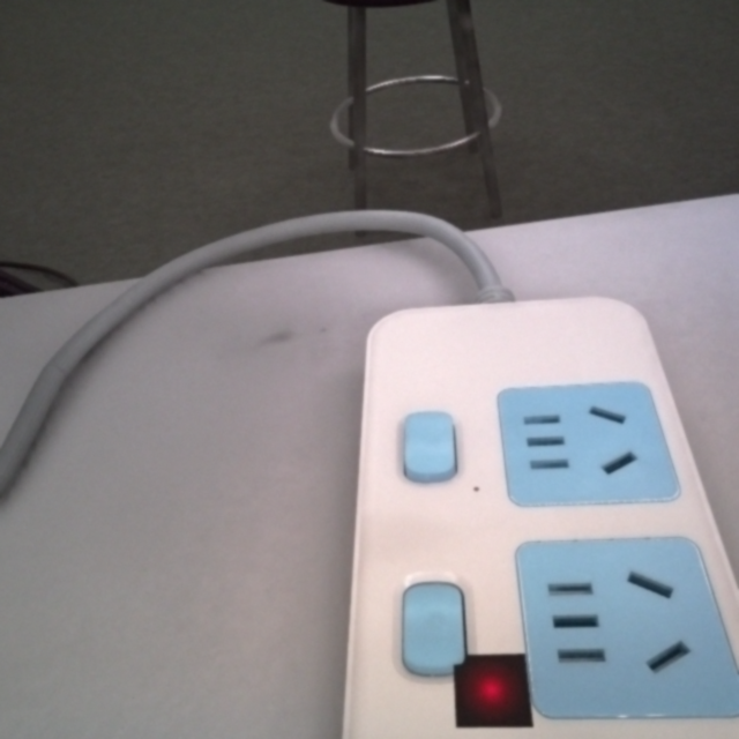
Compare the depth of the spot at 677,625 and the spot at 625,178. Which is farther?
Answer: the spot at 625,178
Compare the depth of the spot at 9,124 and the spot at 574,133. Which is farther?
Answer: the spot at 9,124
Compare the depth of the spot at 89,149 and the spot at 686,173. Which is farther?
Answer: the spot at 89,149
